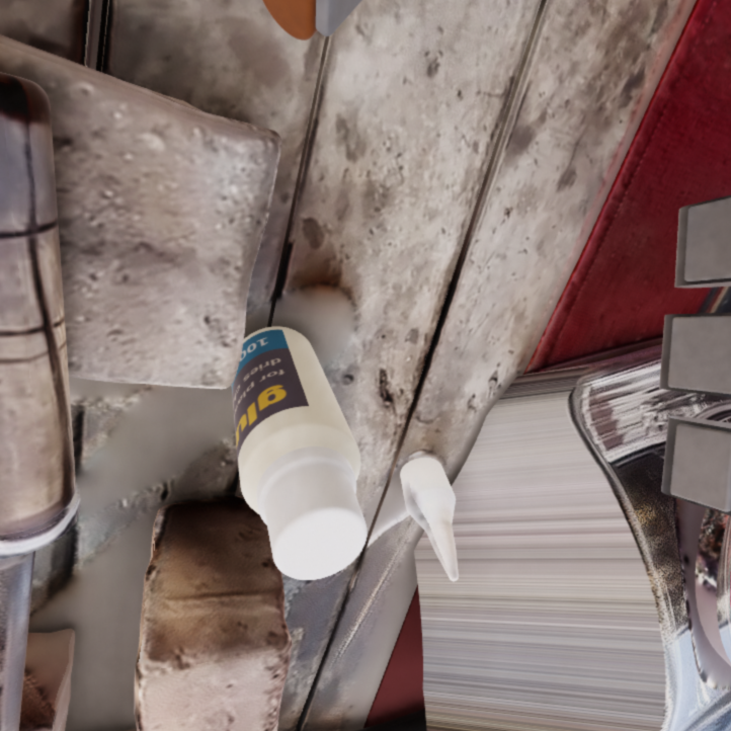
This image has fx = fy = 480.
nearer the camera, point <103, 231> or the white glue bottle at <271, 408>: Point <103, 231>.
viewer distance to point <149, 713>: 21.1cm.
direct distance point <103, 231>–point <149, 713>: 20.4cm.
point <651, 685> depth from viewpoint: 24.2cm.
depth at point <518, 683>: 29.7cm.
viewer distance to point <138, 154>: 15.9cm.
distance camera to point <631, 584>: 25.6cm.
